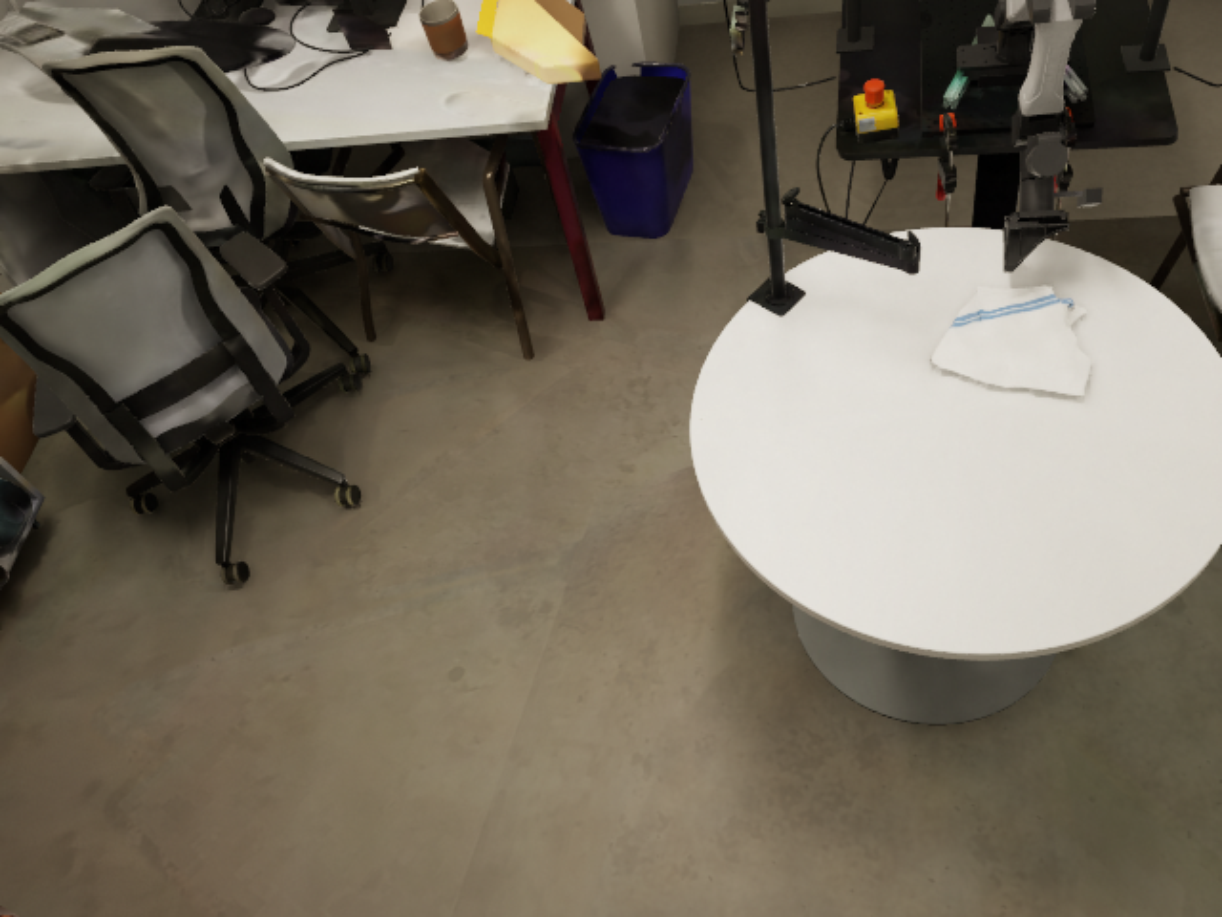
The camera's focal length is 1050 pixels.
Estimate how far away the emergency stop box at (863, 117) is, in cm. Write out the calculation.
Actual size ~ 11.2 cm
Edge pixels: (840, 121), (897, 113)
Apparent size = sqrt((897 - 840)**2 + (121 - 113)**2) = 58 px
Depth = focal length * actual size / apparent size = 1050 * 11.2 / 58 = 202.8 cm
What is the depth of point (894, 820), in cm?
210.1
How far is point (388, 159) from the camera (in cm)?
293.8
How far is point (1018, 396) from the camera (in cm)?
178.2
